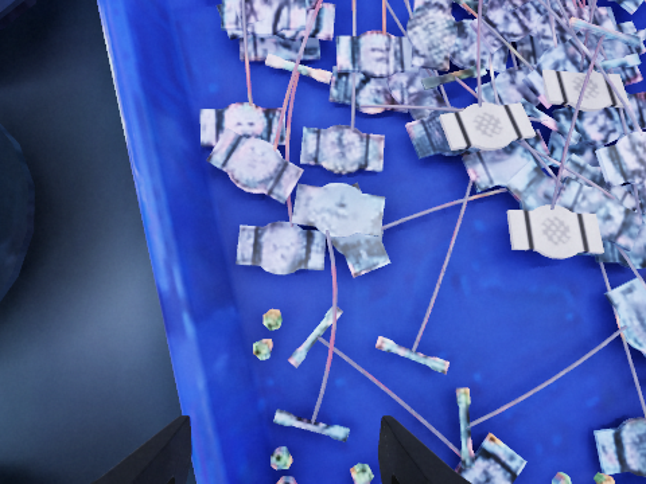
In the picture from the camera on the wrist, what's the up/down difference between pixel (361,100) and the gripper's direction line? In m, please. Roughly 0.097 meters up.
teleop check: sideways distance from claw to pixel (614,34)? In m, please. Estimate: 0.148 meters right.
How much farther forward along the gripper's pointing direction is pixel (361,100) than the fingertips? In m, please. It's 0.109 meters.
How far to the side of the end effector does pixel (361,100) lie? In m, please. Around 0.036 meters right.
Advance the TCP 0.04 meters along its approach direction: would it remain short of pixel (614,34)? yep
